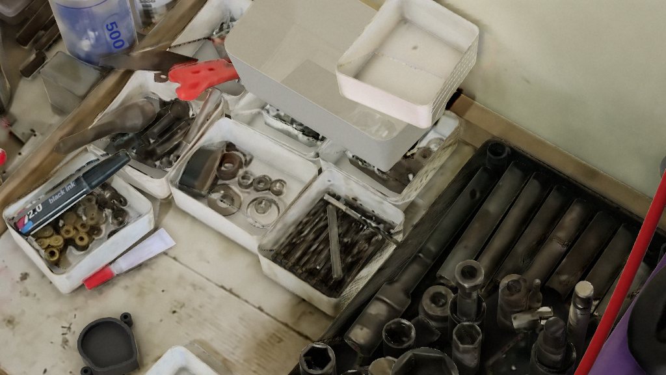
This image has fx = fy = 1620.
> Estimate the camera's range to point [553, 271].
4.8ft.
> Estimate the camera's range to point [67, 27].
5.0ft.
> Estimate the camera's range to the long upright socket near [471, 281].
4.3ft.
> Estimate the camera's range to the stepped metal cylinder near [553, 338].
4.2ft.
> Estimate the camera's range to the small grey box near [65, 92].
5.1ft.
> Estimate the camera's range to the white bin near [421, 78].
4.7ft.
